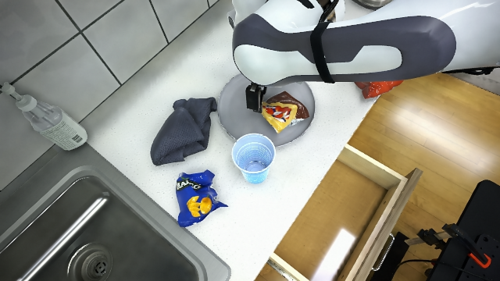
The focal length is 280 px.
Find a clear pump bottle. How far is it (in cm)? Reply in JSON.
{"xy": [67, 129], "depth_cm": 68.2}
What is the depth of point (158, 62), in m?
0.873
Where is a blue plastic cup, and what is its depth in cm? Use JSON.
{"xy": [255, 170], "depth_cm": 68.5}
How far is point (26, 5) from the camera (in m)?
0.546
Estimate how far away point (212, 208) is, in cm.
59.0
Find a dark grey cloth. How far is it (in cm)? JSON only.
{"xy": [171, 140], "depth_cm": 66.4}
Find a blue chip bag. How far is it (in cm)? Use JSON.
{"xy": [194, 194], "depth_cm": 59.5}
